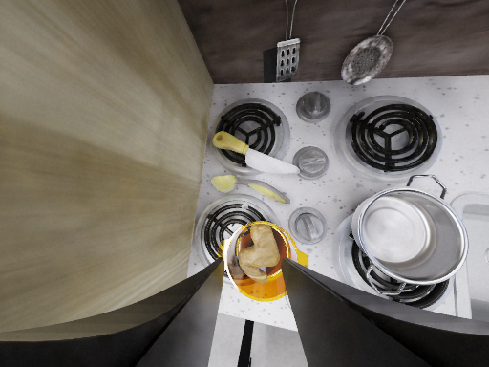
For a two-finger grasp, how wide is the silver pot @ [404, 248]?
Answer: 100 mm
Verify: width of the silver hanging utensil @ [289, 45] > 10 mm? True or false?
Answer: True
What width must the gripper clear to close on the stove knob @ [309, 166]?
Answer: 37 mm
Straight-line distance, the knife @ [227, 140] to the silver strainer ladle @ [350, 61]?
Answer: 194 mm
